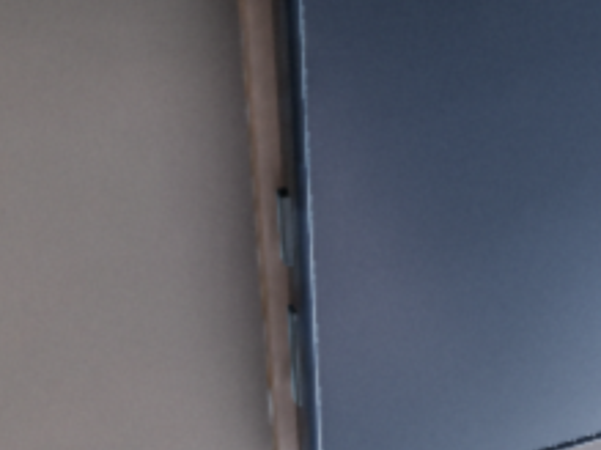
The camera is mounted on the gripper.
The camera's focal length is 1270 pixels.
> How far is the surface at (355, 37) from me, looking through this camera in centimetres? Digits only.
17.8
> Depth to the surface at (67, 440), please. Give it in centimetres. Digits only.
22.6
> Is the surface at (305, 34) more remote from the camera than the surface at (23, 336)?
no
